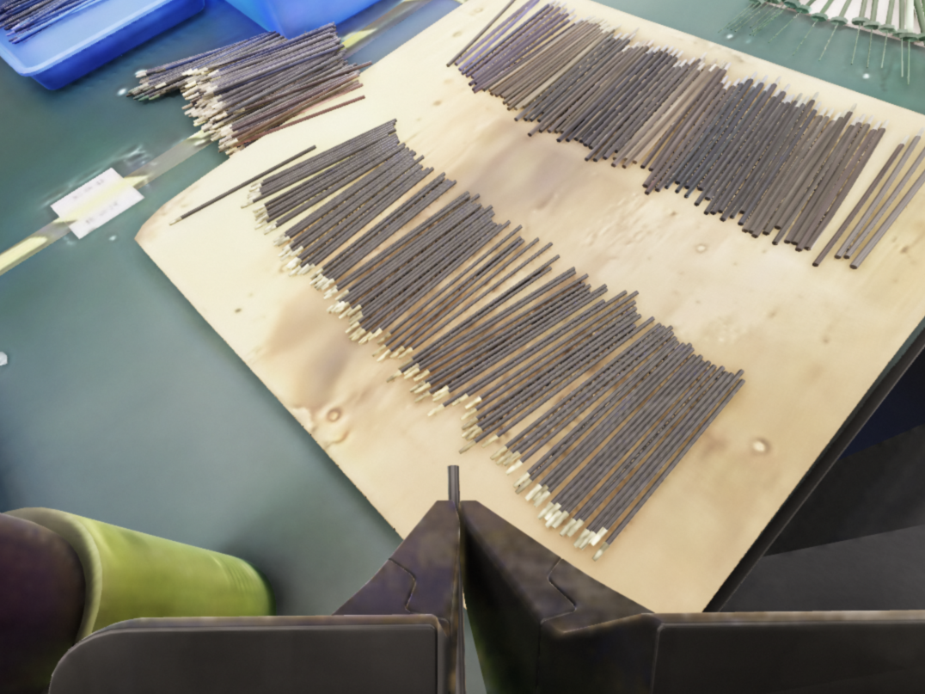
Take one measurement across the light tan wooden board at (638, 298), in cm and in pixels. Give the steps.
Actual size ≈ 42.5 cm
Opposite edges: (359, 87), (828, 442)
Size in the image = sqrt((828 - 359)^2 + (442 - 87)^2) = 588 px
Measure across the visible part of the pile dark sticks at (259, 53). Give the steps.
Actual size ≈ 13.5 cm
Opposite edges: (203, 72), (335, 29)
Size in the image = sqrt((335 - 203)^2 + (72 - 29)^2) = 139 px
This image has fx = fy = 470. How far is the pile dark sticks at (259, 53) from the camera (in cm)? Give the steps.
Depth = focal length * actual size / size in the image = 470 * 13.5 / 139 = 45.6 cm
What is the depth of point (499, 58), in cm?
41.4
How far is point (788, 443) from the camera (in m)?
0.244
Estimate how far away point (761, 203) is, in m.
0.310
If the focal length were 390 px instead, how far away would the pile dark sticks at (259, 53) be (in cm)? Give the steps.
Depth = focal length * actual size / size in the image = 390 * 13.5 / 139 = 37.9 cm
